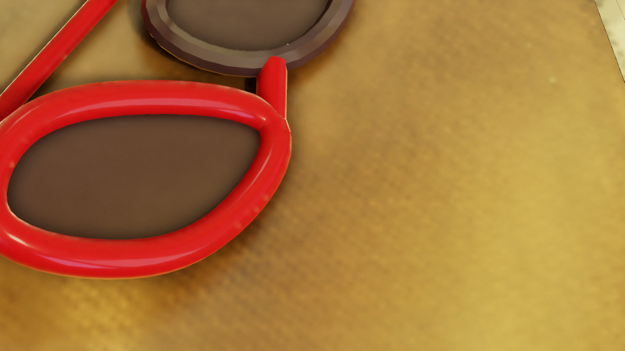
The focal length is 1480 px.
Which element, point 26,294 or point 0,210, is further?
point 26,294

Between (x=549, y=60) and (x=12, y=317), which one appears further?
(x=549, y=60)

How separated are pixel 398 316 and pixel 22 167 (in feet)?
0.325

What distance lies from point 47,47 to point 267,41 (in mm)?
56

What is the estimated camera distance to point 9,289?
1.149 feet

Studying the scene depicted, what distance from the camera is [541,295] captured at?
37.4cm

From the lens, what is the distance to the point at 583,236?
0.384 m

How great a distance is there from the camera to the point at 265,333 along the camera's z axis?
1.171 feet

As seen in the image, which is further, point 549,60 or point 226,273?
point 549,60

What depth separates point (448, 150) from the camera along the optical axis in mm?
388

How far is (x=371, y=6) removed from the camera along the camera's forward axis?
0.403 m

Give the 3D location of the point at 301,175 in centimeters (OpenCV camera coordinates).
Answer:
(-0.3, 0.0, 37.7)

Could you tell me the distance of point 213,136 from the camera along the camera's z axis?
0.364 metres

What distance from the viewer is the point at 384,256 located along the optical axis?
37.1cm

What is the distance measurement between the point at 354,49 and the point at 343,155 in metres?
0.032

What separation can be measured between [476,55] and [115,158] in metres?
0.110

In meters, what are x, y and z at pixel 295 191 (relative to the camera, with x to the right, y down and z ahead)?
(-0.004, 0.004, 0.375)
